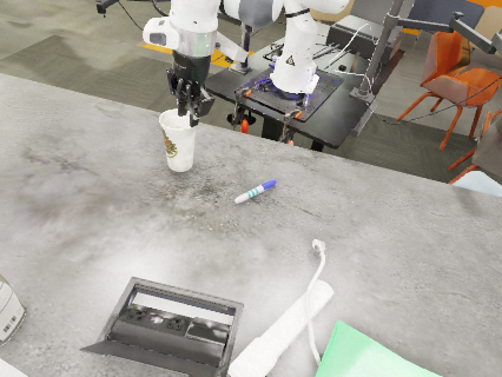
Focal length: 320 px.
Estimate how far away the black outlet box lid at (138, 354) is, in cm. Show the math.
Physical span ≈ 19.7 cm
Edge pixels: (92, 344), (216, 373)
Span in the image = √((216 - 92)² + (373 - 344)²) = 127 px
Distance from the camera = focal length × physical span / span in the image = 320 × 19.7 / 127 = 49.6 cm
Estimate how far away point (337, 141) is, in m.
1.09
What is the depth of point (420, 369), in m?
0.55
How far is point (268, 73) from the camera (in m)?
1.35
